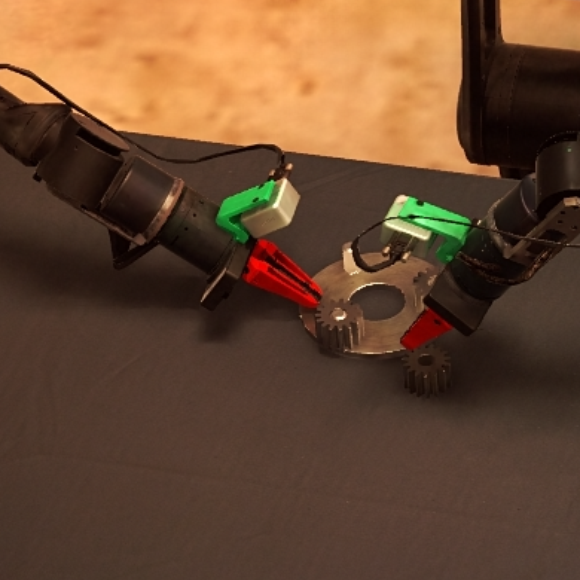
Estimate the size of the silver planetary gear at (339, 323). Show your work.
True span ≈ 4.6 cm
Opposite edges: (339, 299), (339, 349)
Span in the image = 349 - 299 = 50 px
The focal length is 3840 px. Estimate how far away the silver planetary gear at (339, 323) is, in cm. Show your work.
Depth = focal length · true span / span in the image = 3840 · 4.6 / 50 = 353.3 cm
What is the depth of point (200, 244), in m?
3.33
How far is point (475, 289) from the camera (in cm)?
319.7
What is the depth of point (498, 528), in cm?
316.1
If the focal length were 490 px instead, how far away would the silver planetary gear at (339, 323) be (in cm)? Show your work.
Depth = focal length · true span / span in the image = 490 · 4.6 / 50 = 45.1 cm
